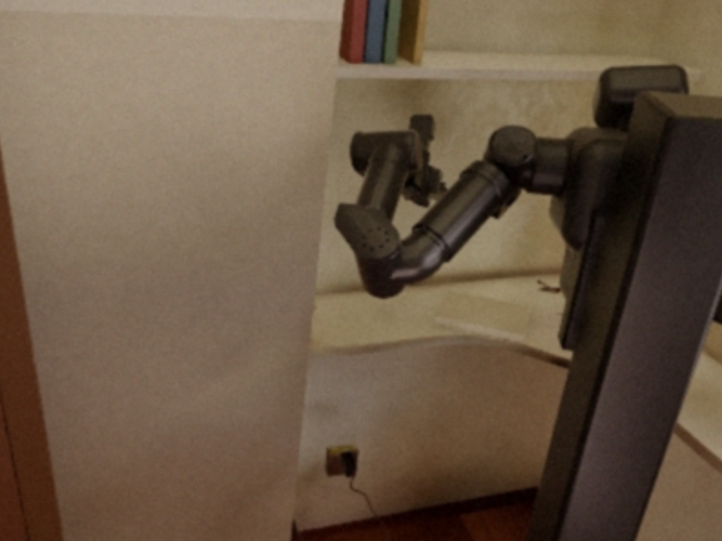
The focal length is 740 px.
Of point (657, 368) and point (330, 396), the lower depth value goes to point (657, 368).
Of point (560, 203) and point (531, 387), the lower depth value goes to point (560, 203).
Of point (177, 365) and point (8, 226), the lower depth value goes to point (8, 226).
By my estimate, point (53, 283) is 1.42 m from the camera.
